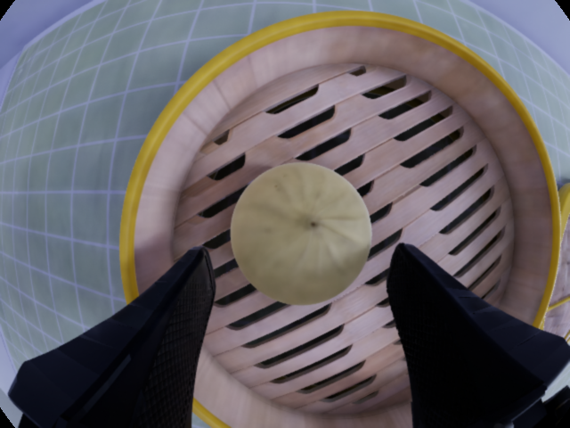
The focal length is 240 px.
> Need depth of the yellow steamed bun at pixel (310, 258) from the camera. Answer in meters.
0.070
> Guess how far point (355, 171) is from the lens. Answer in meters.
0.107
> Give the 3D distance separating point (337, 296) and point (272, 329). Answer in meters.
0.036
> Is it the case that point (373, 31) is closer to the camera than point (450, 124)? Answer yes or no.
yes
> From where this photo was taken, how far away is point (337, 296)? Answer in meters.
0.108
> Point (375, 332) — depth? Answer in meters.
0.107
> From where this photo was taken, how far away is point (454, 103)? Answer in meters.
0.106
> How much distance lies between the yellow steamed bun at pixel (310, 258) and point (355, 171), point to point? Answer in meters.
0.056
